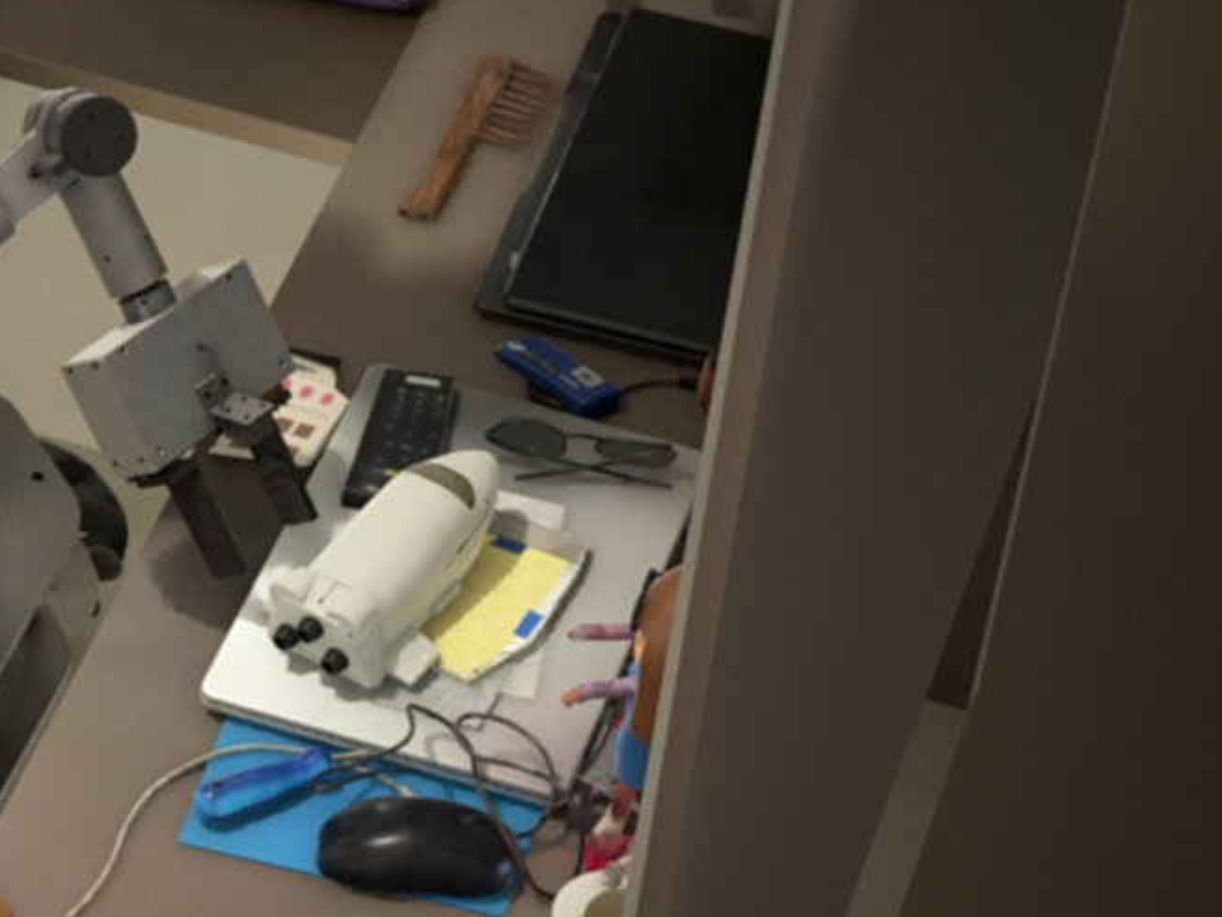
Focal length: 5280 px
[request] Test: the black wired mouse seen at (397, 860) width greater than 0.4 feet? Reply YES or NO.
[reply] NO
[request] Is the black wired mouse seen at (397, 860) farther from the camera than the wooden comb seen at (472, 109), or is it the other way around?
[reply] Farther: the wooden comb
